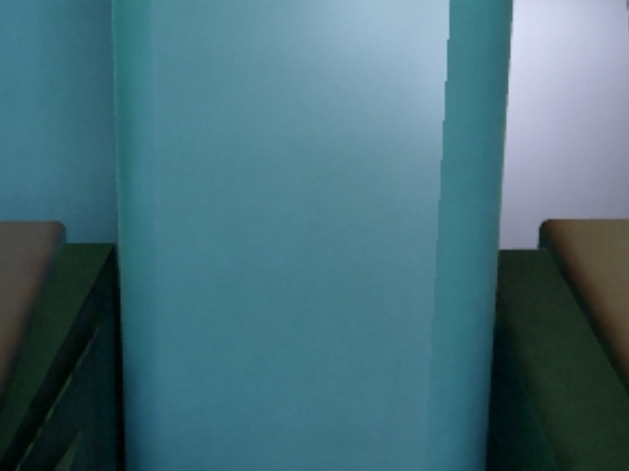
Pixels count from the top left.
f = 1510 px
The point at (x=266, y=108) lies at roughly 4.6 centimetres from the camera.
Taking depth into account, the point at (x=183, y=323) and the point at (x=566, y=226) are 1.9 centimetres apart.
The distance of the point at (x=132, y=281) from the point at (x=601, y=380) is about 1.5 centimetres.
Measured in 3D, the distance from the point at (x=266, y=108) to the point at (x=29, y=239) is 1.6 centimetres.
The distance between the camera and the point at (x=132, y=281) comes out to 4.9 centimetres.
